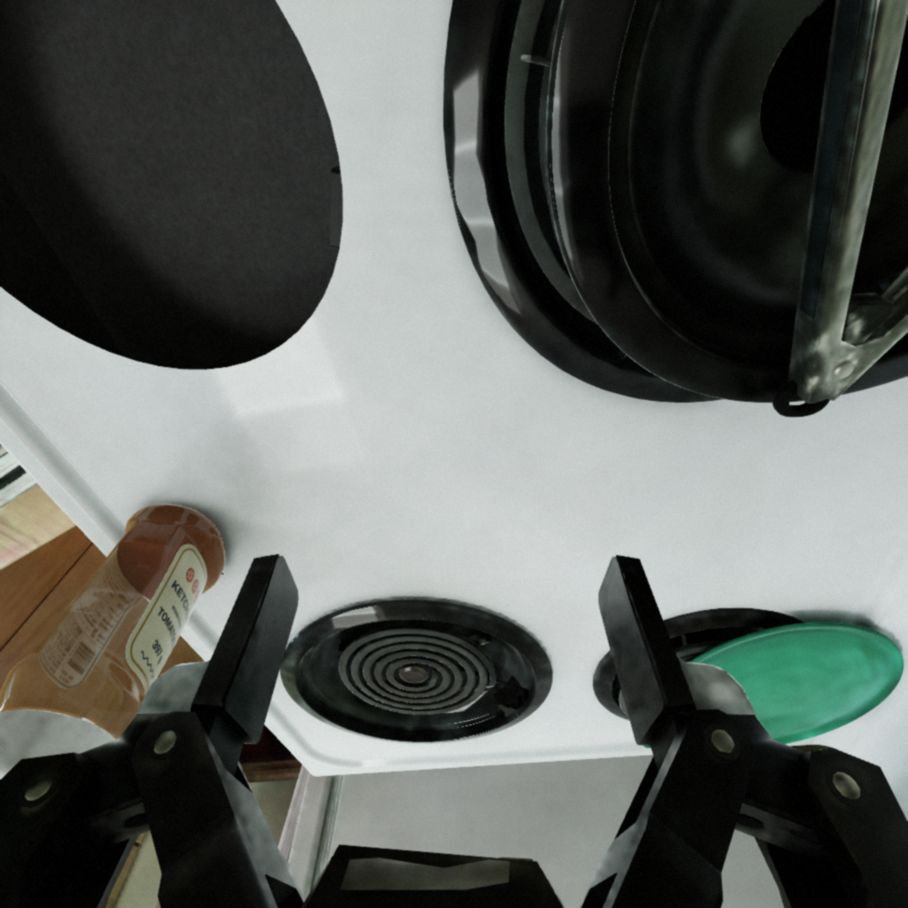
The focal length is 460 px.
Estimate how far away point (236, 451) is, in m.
0.271
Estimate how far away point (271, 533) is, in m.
0.313
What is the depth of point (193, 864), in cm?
6.7
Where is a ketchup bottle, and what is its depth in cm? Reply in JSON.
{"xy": [182, 560], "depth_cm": 27.5}
